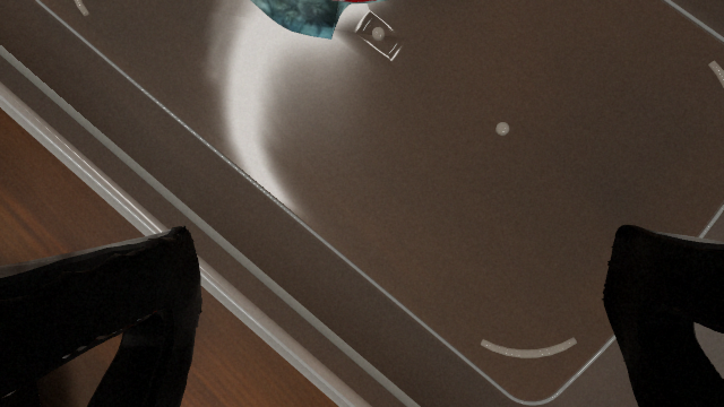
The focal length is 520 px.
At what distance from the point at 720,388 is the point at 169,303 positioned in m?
0.073

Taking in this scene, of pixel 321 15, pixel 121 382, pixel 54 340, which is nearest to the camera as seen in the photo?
pixel 54 340

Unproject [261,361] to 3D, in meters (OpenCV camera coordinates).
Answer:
(-0.040, 0.064, 0.211)

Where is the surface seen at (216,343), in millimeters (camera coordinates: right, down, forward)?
(-59, 57, 213)

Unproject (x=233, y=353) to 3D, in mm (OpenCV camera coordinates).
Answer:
(-52, 61, 212)

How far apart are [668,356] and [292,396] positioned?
0.541 ft

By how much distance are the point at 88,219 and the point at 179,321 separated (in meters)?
0.172

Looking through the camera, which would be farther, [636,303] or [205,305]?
[205,305]

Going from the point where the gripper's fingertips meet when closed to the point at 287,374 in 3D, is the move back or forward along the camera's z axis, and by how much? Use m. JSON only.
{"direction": "forward", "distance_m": 0.127}

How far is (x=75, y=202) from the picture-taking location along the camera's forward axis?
223 mm

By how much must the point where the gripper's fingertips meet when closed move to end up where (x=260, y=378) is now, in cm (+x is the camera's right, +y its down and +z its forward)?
(-4.7, 6.0, 12.7)

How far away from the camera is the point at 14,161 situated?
0.744ft

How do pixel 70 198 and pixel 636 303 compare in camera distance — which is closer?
pixel 636 303

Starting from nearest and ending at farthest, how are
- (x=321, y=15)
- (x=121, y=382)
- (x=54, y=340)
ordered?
1. (x=54, y=340)
2. (x=121, y=382)
3. (x=321, y=15)

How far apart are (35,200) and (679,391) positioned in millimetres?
241

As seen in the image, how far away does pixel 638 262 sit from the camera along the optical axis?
0.244ft

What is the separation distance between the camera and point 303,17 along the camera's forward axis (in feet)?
0.689

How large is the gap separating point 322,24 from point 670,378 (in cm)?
17.9

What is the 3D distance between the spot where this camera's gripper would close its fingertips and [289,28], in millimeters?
159

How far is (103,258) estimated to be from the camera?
56mm

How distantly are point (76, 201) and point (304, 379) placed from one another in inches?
4.81

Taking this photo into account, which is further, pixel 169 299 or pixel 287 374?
pixel 287 374

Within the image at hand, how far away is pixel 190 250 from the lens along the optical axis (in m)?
0.080

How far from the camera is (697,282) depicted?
60 mm

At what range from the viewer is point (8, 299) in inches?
1.64

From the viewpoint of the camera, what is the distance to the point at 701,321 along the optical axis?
0.062m

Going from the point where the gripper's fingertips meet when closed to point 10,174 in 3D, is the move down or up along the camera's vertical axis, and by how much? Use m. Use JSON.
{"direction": "up", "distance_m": 0.023}
